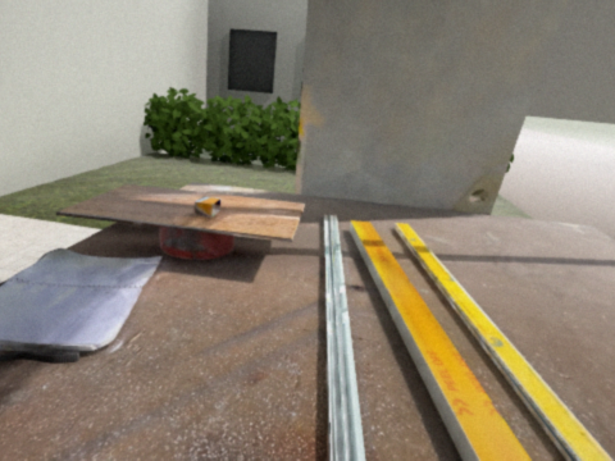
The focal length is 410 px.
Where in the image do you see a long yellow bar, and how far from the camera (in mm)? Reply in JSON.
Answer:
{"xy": [492, 432], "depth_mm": 411}

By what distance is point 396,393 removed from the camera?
48.8cm

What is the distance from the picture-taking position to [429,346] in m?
0.540

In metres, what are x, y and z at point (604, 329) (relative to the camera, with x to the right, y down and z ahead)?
(0.468, 0.157, 0.687)

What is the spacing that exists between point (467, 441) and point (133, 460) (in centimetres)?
30.8

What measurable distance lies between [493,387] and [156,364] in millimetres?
410

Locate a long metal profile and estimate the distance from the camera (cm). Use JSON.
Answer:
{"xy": [340, 447], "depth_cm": 39.4}

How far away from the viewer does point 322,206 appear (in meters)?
1.234

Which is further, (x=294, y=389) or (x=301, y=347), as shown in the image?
(x=301, y=347)

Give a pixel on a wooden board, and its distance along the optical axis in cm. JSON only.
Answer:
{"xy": [145, 201], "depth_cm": 82.2}

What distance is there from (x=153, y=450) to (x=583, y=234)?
1.248 metres

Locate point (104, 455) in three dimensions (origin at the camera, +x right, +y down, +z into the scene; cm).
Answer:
(-18.3, 20.3, 36.0)

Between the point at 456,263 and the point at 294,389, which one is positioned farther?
the point at 456,263

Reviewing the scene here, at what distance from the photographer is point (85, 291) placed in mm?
593

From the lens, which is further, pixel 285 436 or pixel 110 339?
pixel 110 339

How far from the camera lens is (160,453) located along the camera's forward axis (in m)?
0.369

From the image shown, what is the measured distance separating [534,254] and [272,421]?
2.704 feet

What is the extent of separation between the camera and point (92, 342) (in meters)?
0.485

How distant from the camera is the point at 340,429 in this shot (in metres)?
0.415

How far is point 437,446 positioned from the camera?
16.58 inches
